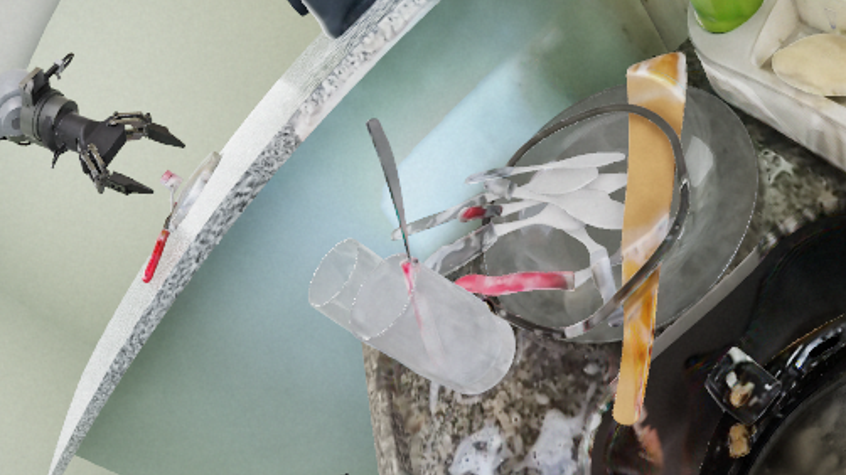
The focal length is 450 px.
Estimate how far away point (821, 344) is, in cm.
19.2
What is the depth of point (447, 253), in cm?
38.1
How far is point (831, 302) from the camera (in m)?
0.252
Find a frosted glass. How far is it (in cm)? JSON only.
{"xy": [410, 334], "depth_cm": 27.8}
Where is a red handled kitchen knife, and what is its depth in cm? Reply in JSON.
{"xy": [385, 145], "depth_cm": 25.0}
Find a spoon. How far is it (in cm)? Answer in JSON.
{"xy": [612, 209], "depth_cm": 31.8}
